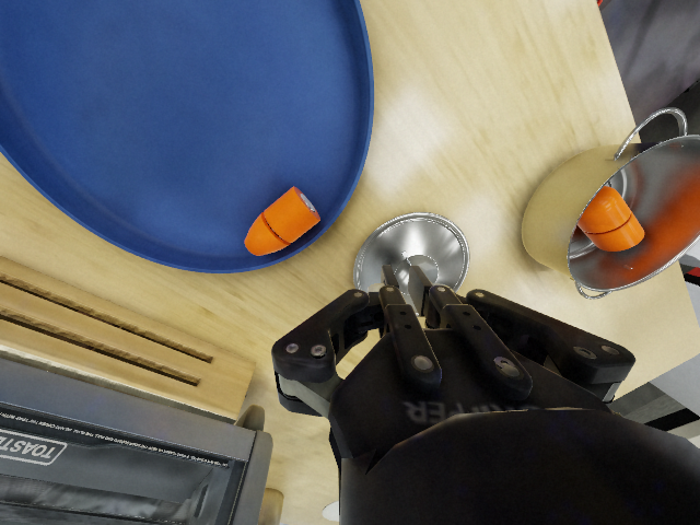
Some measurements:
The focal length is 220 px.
I'd like the distance from the camera to the orange carrot at column 286, row 231. I need it in cm. Answer in JSON.
=> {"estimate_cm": 16.6}
Figure out whether the spot at column 245, row 76 or the pot at column 641, row 182 is nearer the camera. Answer in JSON.
=> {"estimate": "spot at column 245, row 76"}
The spot at column 0, row 380 is how far from the camera, in cm? Answer in JSON.
=> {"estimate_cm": 13.9}
how far away is the pot at column 641, row 182 from the orange carrot at column 286, row 231
I need it in cm. Answer in JSON.
=> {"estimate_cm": 32.6}
